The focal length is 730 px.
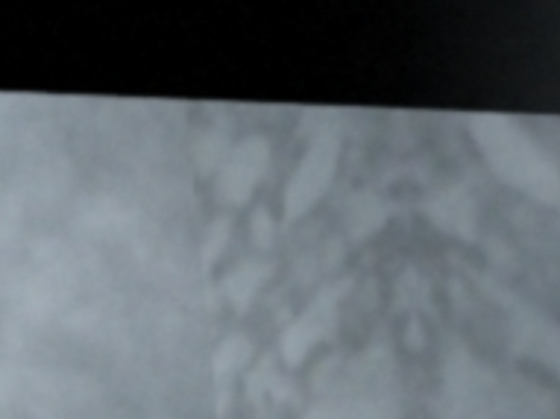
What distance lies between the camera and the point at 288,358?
1.560 feet

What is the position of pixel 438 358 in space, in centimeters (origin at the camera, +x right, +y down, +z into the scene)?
(8.9, 8.4, 40.3)

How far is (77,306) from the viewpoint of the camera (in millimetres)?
630

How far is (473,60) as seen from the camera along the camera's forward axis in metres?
0.169

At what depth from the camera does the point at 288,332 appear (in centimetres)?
47.4

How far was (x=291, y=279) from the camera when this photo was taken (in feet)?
1.537

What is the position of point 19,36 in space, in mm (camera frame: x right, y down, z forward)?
(-29, -19, 85)

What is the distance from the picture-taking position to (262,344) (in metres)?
0.490

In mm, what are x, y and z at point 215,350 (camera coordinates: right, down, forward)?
(-46, 102, 521)

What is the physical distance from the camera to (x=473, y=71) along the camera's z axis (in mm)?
170

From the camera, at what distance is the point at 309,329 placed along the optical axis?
462mm

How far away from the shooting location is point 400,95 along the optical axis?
14.7cm
